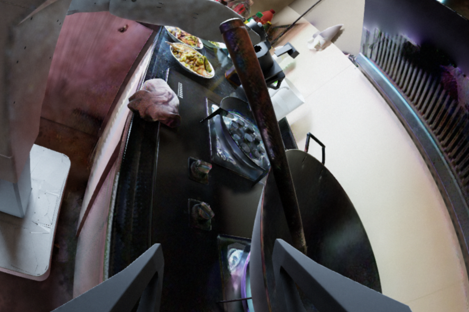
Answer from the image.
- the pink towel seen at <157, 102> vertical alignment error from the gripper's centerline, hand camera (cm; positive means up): +4
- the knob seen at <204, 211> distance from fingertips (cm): 26
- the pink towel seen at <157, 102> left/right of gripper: left
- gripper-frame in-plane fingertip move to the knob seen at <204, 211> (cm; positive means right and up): (-2, -12)
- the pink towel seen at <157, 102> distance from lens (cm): 43
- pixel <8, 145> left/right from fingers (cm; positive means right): -36
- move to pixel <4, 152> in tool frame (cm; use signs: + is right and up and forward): (-38, +2, +19)
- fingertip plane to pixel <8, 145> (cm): 19
